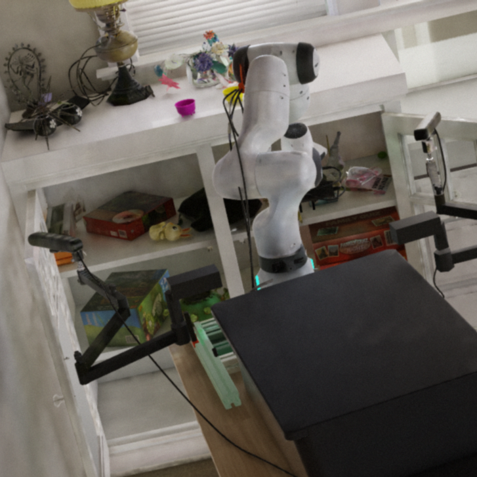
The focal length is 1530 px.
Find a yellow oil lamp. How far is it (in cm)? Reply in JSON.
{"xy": [120, 47], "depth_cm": 445.9}
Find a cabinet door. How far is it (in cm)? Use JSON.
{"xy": [55, 319], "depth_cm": 412.6}
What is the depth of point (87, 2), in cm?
436.4
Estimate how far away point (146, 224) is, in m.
4.625
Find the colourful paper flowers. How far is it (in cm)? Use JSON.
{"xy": [209, 73], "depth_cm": 449.4}
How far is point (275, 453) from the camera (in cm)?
324.5
